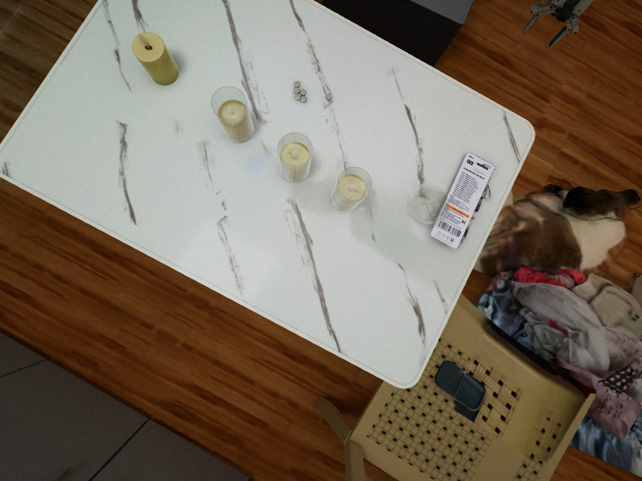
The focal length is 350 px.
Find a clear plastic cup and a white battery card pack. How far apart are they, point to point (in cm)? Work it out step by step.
Clear plastic cup: at (430, 207), depth ≈ 62.9 cm
White battery card pack: at (453, 229), depth ≈ 61.5 cm
Offset across the image ≈ 5.2 cm
Depth offset = 62.9 - 61.5 = 1.4 cm
Distance = √(offset across the image² + depth offset²) = √(5.2² + 1.4²) = 5.4 cm
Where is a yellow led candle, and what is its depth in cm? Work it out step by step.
Pixel: (158, 57)
Edges: (138, 34), (174, 82)
Span in pixels = √((174 - 138)² + (82 - 34)²) = 60 px
Actual span ≈ 9.7 cm
Distance = focal length × actual span / span in pixels = 350 × 9.7 / 60 = 56.6 cm
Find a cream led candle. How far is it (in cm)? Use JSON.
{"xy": [355, 183], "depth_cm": 55.5}
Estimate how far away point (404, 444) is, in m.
0.91
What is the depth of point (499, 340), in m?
0.95
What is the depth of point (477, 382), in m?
0.93
